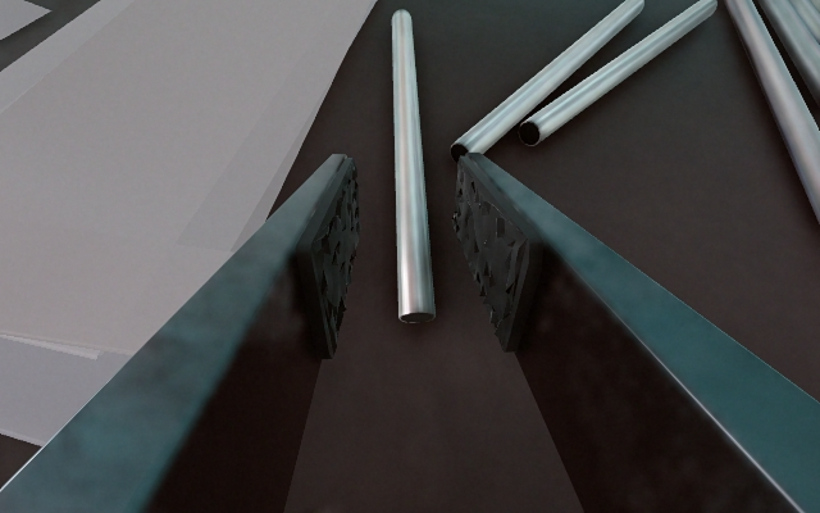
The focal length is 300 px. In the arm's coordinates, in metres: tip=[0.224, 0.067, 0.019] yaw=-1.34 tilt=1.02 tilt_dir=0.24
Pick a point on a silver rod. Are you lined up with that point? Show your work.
Silver rod: pixel (406, 216)
Going straight down, the gripper lands at: (406, 224)
Offset right in the image: about 0.000 m
Offset up in the image: about 0.003 m
Image right, in the arm's axes = (cos(yaw), sin(yaw)) = (cos(-1.34), sin(-1.34)) = (0.229, -0.973)
Image up, in the arm's axes = (-sin(yaw), cos(yaw)) = (0.973, 0.229)
Move = offset right * image right + offset up * image up = 0.000 * (0.229, -0.973) + 0.003 * (0.973, 0.229) = (0.003, 0.001) m
Target = tip + move = (0.224, 0.067) + (0.003, 0.001) = (0.227, 0.068) m
Length of the move = sqrt(0.003^2 + 0.001^2) = 0.003 m
Lined up (within 0.02 m)? 0.003 < 0.02, so yes
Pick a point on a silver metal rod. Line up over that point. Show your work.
Silver metal rod: pixel (800, 122)
Going straight down, the gripper lands at: (406, 224)
Offset right in the image: about 0.178 m
Offset up in the image: about 0.051 m
Image right, in the arm's axes = (cos(yaw), sin(yaw)) = (cos(-1.34), sin(-1.34)) = (0.229, -0.973)
Image up, in the arm's axes = (-sin(yaw), cos(yaw)) = (0.973, 0.229)
Move = offset right * image right + offset up * image up = 0.178 * (0.229, -0.973) + 0.051 * (0.973, 0.229) = (0.090, -0.162) m
Target = tip + move = (0.224, 0.067) + (0.090, -0.162) = (0.314, -0.095) m
Length of the move = sqrt(0.090^2 + (-0.162)^2) = 0.185 m
Already lined up (within 0.02 m)? 0.185 >= 0.02, so no
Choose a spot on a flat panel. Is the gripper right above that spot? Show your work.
Flat panel: pixel (16, 82)
Going straight down, the gripper lands at: (406, 224)
Offset right in the image: about -0.187 m
Offset up in the image: about 0.092 m
Image right, in the arm's axes = (cos(yaw), sin(yaw)) = (cos(-1.34), sin(-1.34)) = (0.229, -0.973)
Image up, in the arm's axes = (-sin(yaw), cos(yaw)) = (0.973, 0.229)
Move = offset right * image right + offset up * image up = -0.187 * (0.229, -0.973) + 0.092 * (0.973, 0.229) = (0.047, 0.203) m
Target = tip + move = (0.224, 0.067) + (0.047, 0.203) = (0.271, 0.270) m
Length of the move = sqrt(0.047^2 + 0.203^2) = 0.208 m
Lined up (within 0.02 m)? 0.208 >= 0.02, so no
